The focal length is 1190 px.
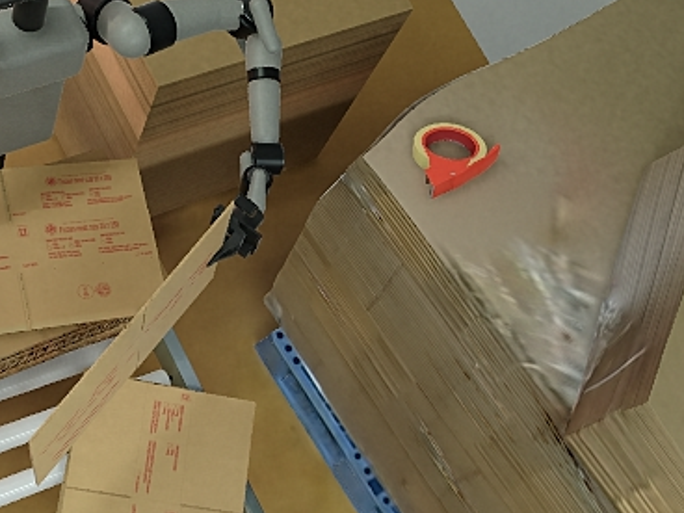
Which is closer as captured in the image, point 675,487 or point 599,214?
point 675,487

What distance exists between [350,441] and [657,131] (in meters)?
1.144

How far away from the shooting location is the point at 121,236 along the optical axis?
7.895 ft

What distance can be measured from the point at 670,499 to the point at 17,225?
136.0 centimetres

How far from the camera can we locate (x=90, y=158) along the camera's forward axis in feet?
8.112

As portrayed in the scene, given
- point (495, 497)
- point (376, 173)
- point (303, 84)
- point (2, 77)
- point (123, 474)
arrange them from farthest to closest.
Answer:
1. point (303, 84)
2. point (495, 497)
3. point (376, 173)
4. point (123, 474)
5. point (2, 77)

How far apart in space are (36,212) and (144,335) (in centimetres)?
45.0

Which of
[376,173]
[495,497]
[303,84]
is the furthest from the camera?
[303,84]

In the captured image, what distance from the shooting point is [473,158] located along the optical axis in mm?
2594

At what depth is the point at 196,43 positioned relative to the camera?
9.383 ft

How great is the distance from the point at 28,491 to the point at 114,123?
113.1 cm

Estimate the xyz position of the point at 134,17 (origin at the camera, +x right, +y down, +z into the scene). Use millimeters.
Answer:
(-372, -426, 2142)

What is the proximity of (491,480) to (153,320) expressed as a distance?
1049 millimetres

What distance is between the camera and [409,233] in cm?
256.2

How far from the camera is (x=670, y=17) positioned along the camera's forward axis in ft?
9.731

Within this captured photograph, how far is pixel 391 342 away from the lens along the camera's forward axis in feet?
9.295

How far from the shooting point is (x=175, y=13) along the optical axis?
7.188 feet

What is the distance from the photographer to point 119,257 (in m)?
2.384

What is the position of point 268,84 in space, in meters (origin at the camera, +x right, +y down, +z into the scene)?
(-0.143, -0.328, 2.310)

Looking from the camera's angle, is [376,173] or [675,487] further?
[376,173]

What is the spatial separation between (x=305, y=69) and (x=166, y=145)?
0.410 meters

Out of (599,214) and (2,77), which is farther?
(599,214)

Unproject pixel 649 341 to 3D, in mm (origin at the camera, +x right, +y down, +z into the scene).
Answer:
(584, 164, 2336)
